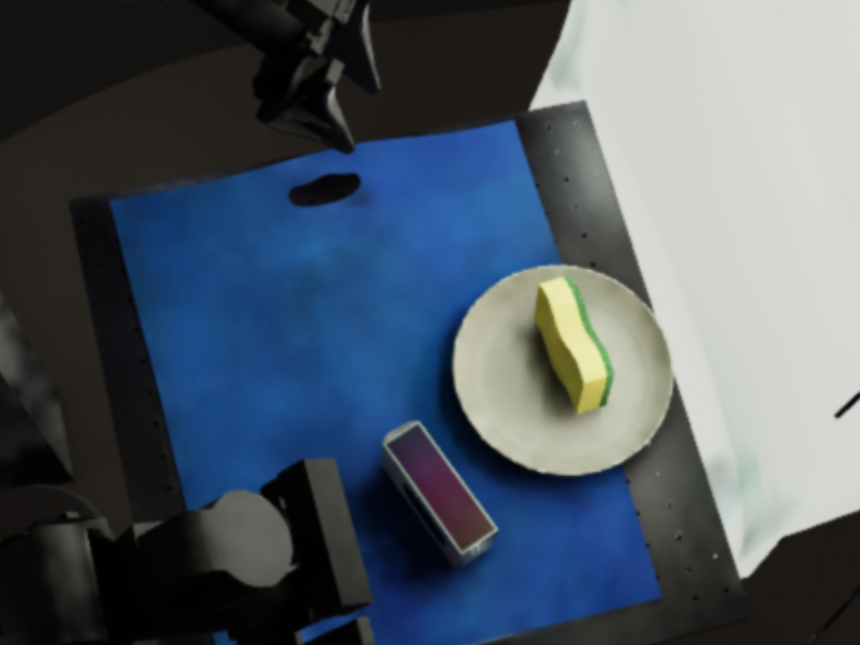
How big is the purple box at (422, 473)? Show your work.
Real size ≈ 12.7 cm
Opposite edges: (392, 430), (479, 553)
Size in pixels = √((479 − 392)² + (553 − 430)²) = 151 px
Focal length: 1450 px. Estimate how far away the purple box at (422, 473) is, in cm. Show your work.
Distance from the camera = focal length × real size / size in pixels = 1450 × 12.7 / 151 = 122.0 cm
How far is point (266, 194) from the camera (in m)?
1.342
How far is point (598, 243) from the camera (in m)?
1.363
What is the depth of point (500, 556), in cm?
125.7
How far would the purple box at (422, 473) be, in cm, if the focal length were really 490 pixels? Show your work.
Distance from the camera = focal length × real size / size in pixels = 490 × 12.7 / 151 = 41.2 cm
